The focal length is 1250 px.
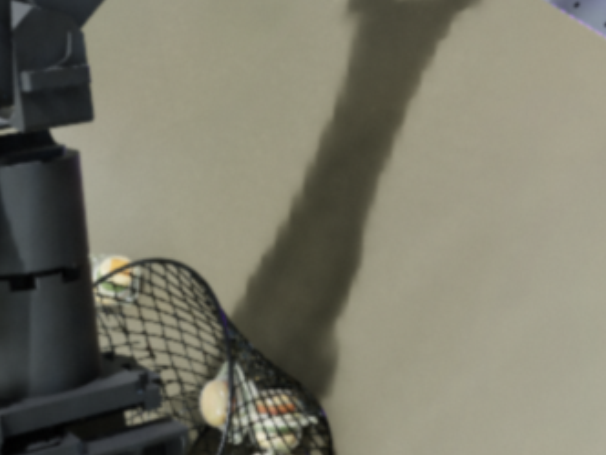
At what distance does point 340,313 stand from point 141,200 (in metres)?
0.236

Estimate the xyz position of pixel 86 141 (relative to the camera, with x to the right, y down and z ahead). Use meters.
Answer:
(-0.168, -0.066, 0.970)

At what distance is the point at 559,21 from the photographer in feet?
2.325

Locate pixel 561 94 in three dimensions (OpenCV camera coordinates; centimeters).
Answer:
(14.0, -7.2, 67.9)

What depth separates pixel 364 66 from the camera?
2.623 ft

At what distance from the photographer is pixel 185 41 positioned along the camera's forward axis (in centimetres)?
95.4

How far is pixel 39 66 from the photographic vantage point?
1.706ft

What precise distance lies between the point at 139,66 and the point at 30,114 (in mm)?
466

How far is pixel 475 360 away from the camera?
2.045 feet

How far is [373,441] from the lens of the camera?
63.8cm

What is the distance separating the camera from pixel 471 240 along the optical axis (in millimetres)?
666

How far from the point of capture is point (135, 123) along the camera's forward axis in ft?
3.077
